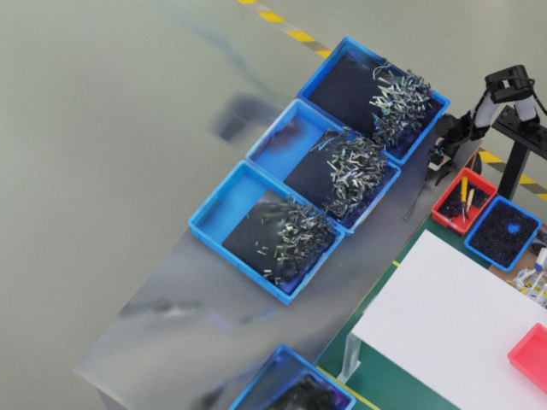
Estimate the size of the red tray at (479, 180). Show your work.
Physical size: about 20.1 cm
Edge pixels: (444, 226), (481, 176)
Size in pixels = sqrt((481 - 444)^2 + (226 - 176)^2) = 62 px
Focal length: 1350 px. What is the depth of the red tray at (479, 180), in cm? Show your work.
Distance = focal length * physical size / size in pixels = 1350 * 20.1 / 62 = 437.7 cm
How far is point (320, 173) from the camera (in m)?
4.332
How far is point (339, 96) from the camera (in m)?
4.486
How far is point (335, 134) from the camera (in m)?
4.437
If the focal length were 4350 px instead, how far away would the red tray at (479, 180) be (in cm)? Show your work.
Distance = focal length * physical size / size in pixels = 4350 * 20.1 / 62 = 1410.2 cm
